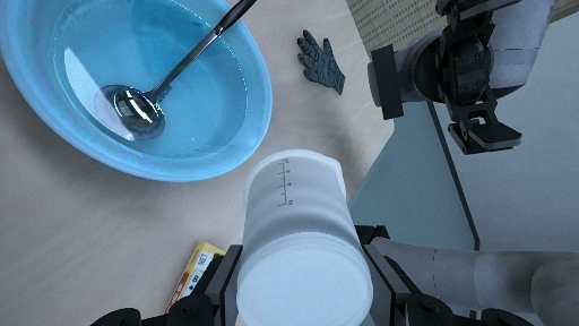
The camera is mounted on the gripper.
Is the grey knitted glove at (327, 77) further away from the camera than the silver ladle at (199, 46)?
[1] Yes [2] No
1
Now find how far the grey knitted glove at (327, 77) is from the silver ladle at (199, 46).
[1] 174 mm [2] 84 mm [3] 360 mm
3
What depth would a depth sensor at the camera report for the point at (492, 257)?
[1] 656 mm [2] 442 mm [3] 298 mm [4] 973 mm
2
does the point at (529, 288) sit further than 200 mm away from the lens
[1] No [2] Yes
2
